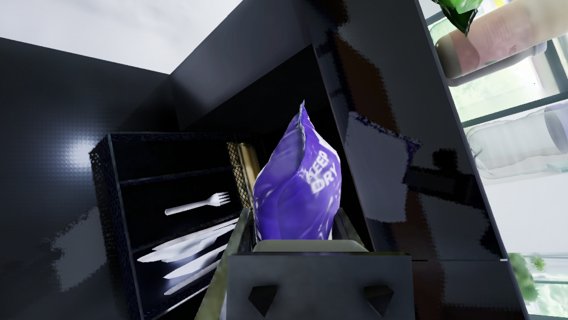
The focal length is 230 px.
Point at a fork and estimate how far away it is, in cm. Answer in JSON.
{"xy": [213, 201], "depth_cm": 45.4}
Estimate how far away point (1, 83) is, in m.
0.283
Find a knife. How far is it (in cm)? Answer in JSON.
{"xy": [153, 256], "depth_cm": 34.7}
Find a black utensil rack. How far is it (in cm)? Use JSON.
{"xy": [128, 174], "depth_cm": 35.5}
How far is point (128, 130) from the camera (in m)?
0.378
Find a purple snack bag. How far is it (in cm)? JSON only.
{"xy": [305, 181], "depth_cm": 10.0}
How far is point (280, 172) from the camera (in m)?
0.099
